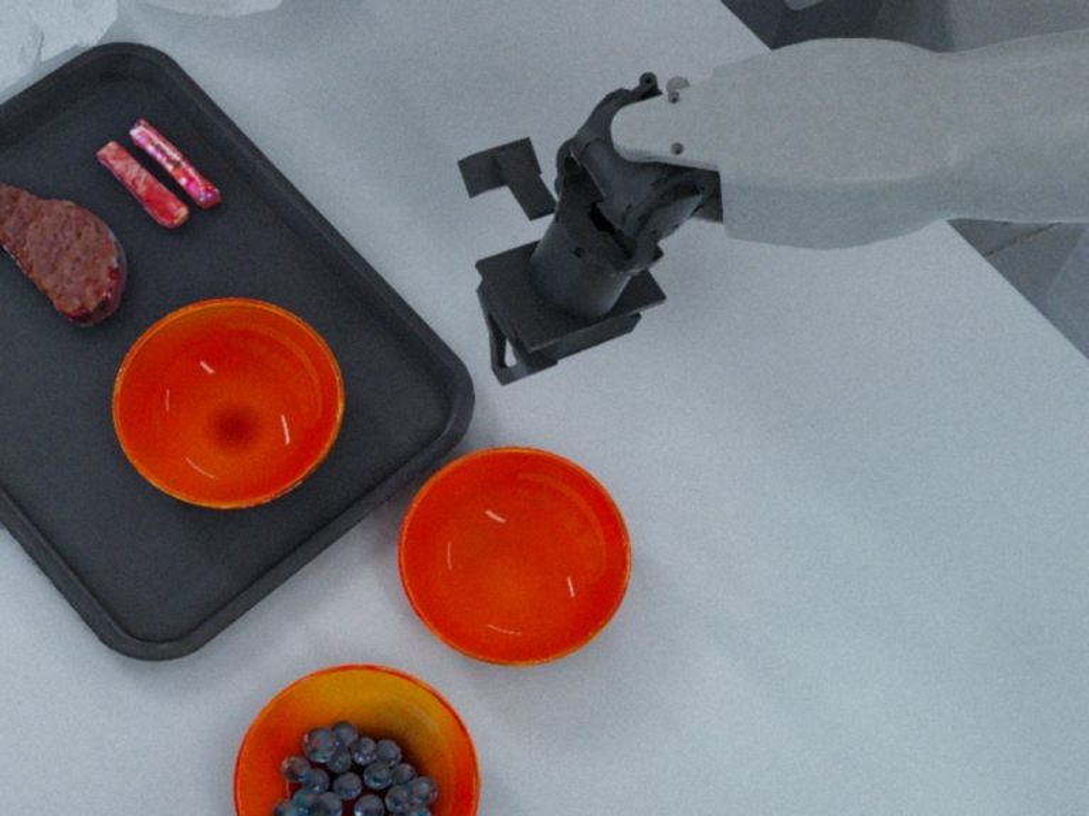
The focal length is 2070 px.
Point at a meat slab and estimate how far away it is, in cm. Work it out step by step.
Pixel: (85, 274)
Edges: (26, 274), (93, 215)
Size in pixels = √((93 − 26)² + (274 − 215)²) = 89 px
Real size ≈ 6.4 cm
Depth = focal length × real size ÷ size in pixels = 2070 × 6.4 ÷ 89 = 148.9 cm
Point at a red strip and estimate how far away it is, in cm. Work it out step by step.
Pixel: (199, 183)
Edges: (134, 126), (215, 203)
Size in pixels = √((215 − 134)² + (203 − 126)²) = 112 px
Real size ≈ 8.5 cm
Depth = focal length × real size ÷ size in pixels = 2070 × 8.5 ÷ 112 = 157.1 cm
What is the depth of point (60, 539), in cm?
140.0
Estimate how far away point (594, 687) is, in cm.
138.5
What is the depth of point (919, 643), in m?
1.41
